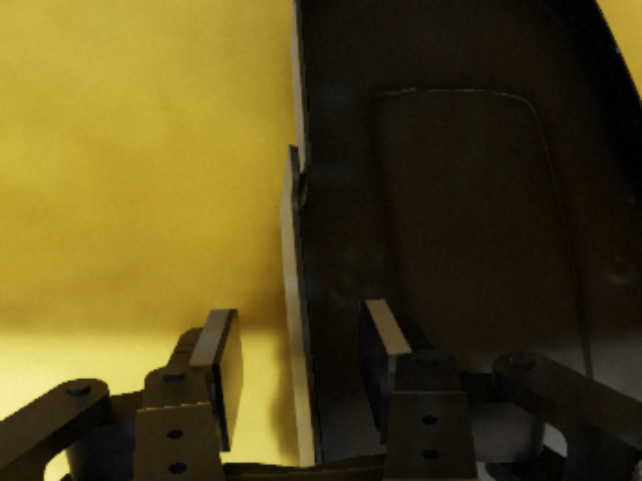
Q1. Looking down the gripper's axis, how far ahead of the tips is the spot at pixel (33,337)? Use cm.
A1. about 3.1 cm

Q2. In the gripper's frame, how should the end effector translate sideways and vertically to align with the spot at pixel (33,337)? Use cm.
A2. 8.7 cm to the left, 1.3 cm down

